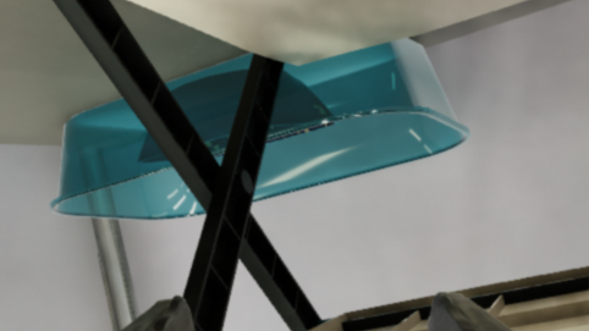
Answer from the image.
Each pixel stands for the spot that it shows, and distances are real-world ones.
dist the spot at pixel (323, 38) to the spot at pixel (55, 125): 32.1 cm.
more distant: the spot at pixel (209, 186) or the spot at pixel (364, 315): The spot at pixel (364, 315).
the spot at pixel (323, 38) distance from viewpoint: 51.4 cm.
